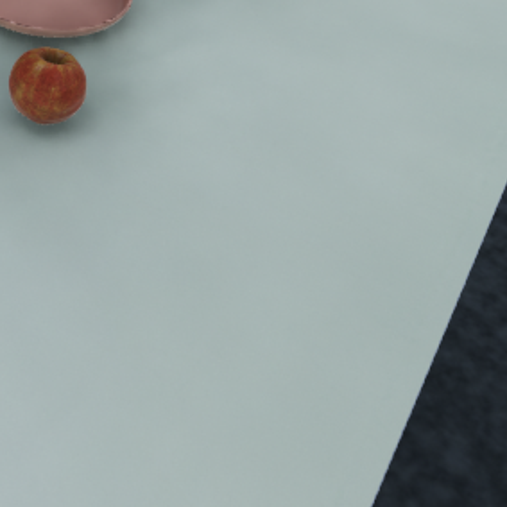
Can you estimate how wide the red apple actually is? 7.3 cm
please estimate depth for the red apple 98.8 cm
